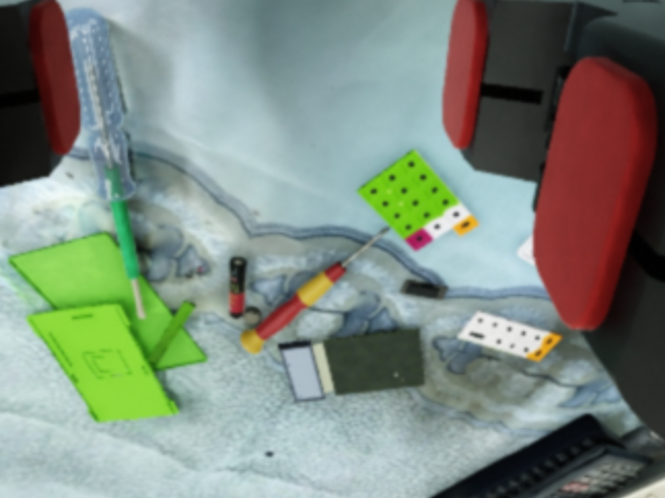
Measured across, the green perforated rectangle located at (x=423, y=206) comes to 38 mm.
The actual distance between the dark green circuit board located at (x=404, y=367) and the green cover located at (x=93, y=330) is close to 209 mm.
